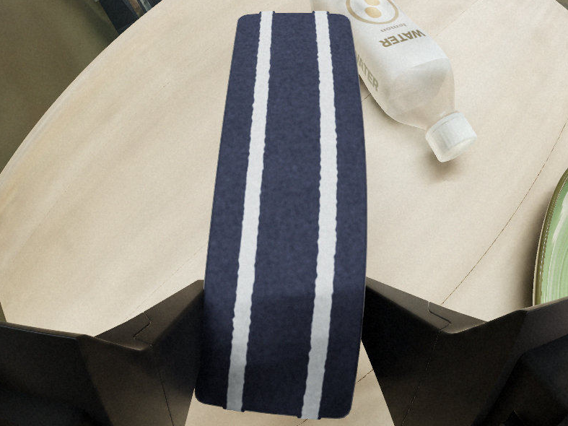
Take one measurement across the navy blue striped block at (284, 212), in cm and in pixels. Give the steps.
Physical span ≈ 4.9 cm
Endpoints: (212, 206), (367, 219)
Span in the image = √((367 − 212)² + (219 − 206)²) = 156 px
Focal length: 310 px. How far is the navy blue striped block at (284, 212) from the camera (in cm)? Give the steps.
Depth = focal length × physical span ÷ span in the image = 310 × 4.9 ÷ 156 = 9.7 cm
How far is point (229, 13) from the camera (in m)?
0.28
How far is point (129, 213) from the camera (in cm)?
25.6
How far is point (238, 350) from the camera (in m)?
0.09
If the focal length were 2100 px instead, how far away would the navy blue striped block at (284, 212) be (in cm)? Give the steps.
Depth = focal length × physical span ÷ span in the image = 2100 × 4.9 ÷ 156 = 66.0 cm
